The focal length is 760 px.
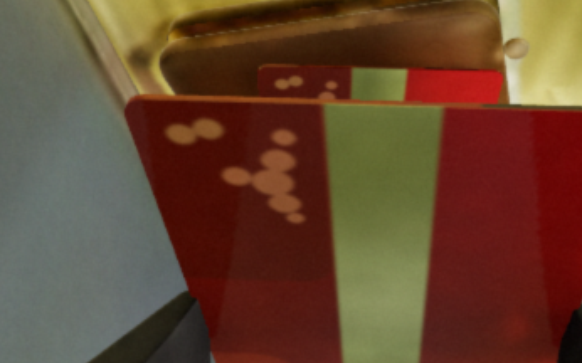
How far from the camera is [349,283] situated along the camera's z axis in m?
0.105

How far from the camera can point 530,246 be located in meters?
0.093

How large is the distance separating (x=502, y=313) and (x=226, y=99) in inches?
2.13

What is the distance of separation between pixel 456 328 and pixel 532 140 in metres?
0.043

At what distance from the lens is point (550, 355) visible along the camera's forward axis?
11.7 cm

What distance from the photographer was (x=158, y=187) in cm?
9.1

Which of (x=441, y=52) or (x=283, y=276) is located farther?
(x=441, y=52)

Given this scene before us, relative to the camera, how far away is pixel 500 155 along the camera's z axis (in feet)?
0.263

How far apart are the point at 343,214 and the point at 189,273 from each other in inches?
1.02

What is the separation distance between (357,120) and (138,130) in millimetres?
23

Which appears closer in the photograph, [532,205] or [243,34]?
[532,205]

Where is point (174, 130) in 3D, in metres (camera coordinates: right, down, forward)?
(-0.012, -0.006, 0.083)

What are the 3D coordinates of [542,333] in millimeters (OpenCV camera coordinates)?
(37, 23, 111)

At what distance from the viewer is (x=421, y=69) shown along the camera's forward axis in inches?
6.48

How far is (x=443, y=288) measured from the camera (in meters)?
0.104

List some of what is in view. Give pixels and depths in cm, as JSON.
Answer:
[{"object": "red credit card", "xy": [475, 261], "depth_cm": 9.7}]

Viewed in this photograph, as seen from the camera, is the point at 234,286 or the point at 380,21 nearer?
the point at 234,286

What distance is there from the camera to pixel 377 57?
0.167 metres
